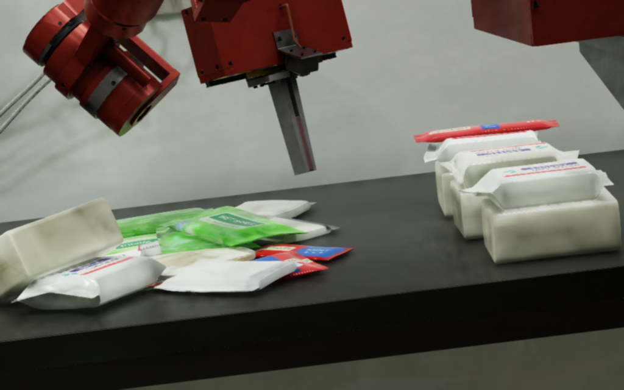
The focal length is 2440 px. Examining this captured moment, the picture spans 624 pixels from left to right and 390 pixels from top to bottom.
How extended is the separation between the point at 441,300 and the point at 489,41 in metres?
0.639

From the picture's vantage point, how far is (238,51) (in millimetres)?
2330

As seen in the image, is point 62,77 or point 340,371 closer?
point 62,77

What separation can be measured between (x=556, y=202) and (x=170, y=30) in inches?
25.05

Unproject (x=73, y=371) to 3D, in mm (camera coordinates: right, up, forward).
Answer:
(-222, -164, 2274)

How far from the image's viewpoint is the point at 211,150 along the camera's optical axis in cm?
279.2

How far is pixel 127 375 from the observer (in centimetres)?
227.9

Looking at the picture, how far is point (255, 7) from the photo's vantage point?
2350 millimetres

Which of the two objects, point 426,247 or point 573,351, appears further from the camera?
point 573,351

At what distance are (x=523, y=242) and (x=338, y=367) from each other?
0.600 meters

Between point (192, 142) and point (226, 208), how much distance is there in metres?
0.231

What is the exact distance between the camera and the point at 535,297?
2.240 metres

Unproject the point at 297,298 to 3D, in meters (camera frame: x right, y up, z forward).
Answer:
(-0.013, -0.095, 2.248)

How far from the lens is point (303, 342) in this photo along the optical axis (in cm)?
229.1

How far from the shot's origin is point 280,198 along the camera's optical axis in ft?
9.041

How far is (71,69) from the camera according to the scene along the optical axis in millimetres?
2214

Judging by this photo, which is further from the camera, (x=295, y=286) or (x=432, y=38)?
(x=432, y=38)
